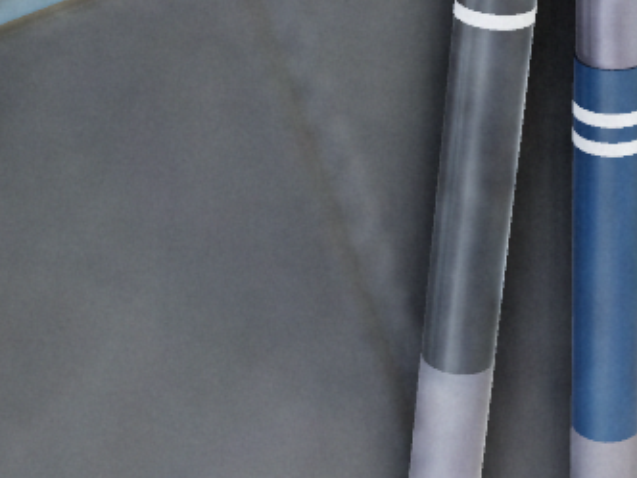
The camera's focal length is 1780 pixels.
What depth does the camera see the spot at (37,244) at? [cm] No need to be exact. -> I'd estimate 17cm.
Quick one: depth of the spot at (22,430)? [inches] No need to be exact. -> It's roughly 7in from the lens.
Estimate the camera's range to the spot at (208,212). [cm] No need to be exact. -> The depth is 17cm.
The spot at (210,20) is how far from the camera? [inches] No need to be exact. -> About 6in.
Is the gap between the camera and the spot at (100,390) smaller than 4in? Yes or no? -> no
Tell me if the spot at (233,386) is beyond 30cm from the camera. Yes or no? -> no
